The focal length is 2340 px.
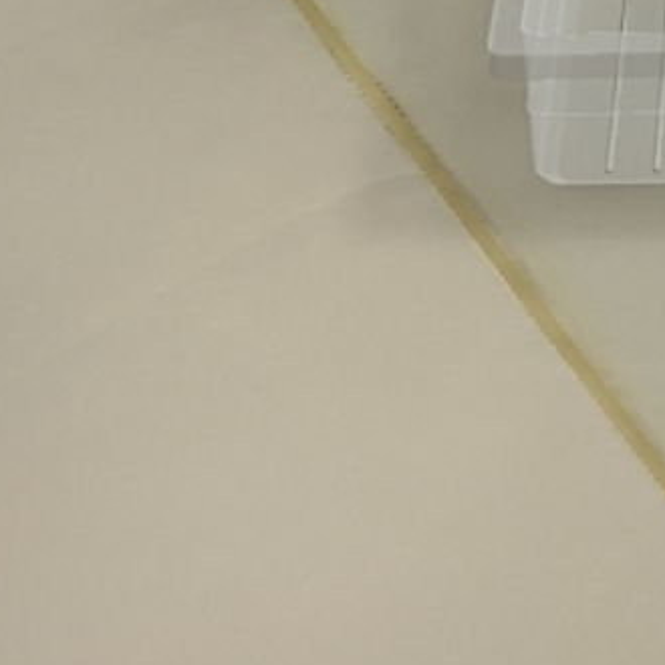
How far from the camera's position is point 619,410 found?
1.504 feet

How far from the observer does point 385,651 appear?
1.389 ft

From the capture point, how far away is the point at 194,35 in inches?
22.58

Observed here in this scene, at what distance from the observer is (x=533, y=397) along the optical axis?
1.525 ft

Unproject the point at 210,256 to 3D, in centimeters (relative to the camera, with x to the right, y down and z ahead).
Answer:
(-2.6, -1.6, 51.1)

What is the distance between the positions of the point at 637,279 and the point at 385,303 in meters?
0.053

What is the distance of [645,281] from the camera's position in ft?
1.590

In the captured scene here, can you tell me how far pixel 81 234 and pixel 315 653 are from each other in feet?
0.448

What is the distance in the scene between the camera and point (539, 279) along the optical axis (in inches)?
19.30

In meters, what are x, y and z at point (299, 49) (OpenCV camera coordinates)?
(-0.008, -0.068, 0.563)

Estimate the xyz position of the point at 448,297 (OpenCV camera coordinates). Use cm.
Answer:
(2.4, -0.7, 49.0)

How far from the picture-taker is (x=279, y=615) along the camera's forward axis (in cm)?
43.4

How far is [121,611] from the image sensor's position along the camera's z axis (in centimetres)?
44.0

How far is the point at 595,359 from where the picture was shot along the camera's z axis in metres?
0.470
